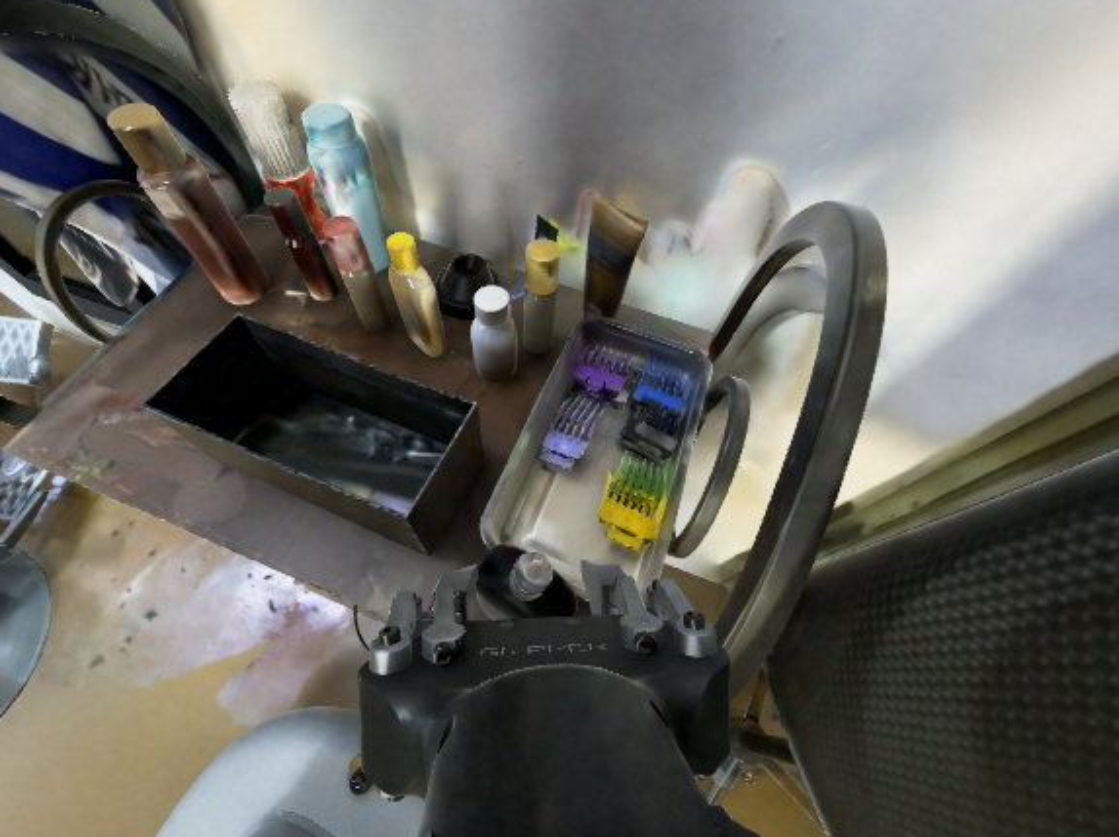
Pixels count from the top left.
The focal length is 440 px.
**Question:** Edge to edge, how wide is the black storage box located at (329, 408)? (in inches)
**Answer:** 5.0 in.

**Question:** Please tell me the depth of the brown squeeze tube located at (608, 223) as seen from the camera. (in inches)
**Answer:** 15.3 in.

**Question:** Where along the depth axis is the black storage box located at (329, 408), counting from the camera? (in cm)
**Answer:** 43.3 cm.

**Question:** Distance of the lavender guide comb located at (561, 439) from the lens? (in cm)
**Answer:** 39.5 cm.

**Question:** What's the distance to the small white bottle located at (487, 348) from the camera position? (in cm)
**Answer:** 40.9 cm.

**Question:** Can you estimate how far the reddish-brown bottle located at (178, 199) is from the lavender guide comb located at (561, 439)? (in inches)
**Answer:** 16.0 in.

